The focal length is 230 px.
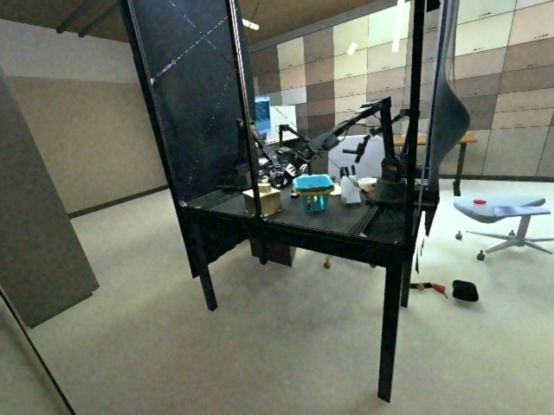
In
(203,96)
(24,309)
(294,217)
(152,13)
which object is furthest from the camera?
(24,309)

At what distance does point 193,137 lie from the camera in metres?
1.428

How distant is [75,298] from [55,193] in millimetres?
830

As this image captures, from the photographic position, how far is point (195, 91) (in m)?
1.407

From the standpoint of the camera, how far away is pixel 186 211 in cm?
133.5

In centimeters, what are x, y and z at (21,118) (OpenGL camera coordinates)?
(-162.8, 56.5, -148.5)

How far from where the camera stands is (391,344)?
893 mm

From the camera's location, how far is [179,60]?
4.277ft

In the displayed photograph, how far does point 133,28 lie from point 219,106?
1.935 ft

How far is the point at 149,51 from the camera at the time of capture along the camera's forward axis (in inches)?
45.83

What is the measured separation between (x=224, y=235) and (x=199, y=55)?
120.5 centimetres

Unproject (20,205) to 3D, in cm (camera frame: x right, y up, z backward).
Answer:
(-167.2, 1.4, -152.0)

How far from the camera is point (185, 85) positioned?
52.87 inches

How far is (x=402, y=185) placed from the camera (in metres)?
1.041

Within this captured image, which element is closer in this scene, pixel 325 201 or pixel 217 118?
pixel 325 201

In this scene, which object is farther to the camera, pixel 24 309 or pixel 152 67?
pixel 24 309

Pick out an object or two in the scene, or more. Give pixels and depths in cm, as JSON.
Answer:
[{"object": "light blue basket", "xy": [321, 182], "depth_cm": 126.3}]

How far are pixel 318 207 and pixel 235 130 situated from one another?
0.971 meters
